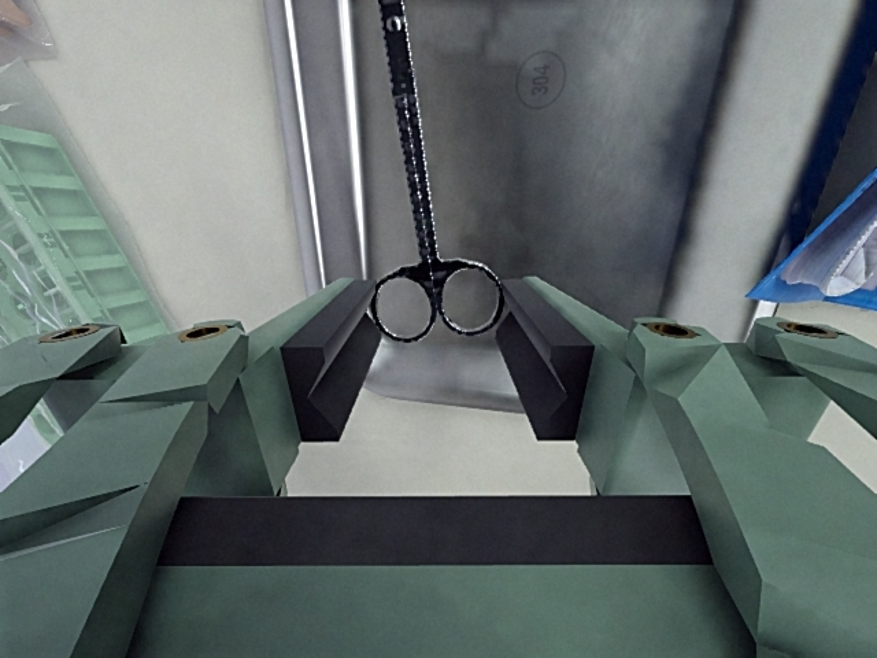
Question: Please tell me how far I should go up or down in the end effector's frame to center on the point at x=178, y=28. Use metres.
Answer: Move 0.12 metres up.

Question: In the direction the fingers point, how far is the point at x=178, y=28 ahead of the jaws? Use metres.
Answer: 0.10 metres from the fingertips.

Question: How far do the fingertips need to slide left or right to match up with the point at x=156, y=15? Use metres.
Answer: Should be 0.14 metres to the left.

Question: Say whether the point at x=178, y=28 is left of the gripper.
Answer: yes

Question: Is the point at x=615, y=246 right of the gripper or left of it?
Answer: Going by the photo, right.

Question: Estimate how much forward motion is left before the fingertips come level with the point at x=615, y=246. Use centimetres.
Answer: That'd be 5 centimetres.

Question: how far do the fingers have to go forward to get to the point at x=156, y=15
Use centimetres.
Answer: 11 centimetres along the approach axis.

